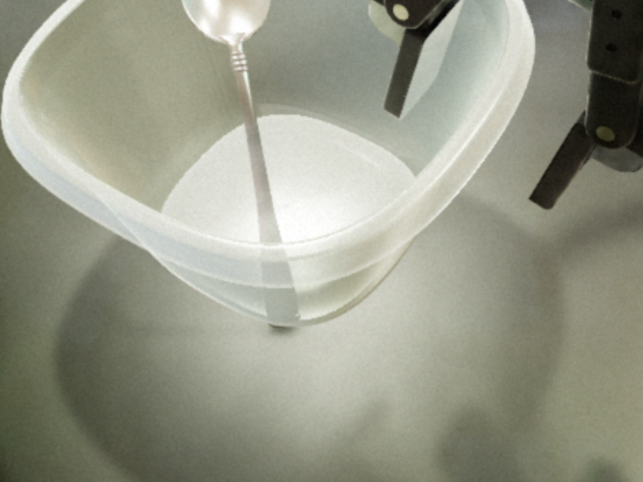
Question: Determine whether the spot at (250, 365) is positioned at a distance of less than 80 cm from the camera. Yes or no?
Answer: Yes

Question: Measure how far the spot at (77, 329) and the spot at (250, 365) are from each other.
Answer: 7.1 cm

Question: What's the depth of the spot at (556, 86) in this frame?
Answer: 41.3 cm

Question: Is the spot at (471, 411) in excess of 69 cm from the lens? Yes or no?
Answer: No

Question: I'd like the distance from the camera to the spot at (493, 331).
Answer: 34.3 cm

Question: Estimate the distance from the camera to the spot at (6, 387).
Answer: 34.3 cm

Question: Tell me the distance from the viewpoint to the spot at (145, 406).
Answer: 33.4 cm

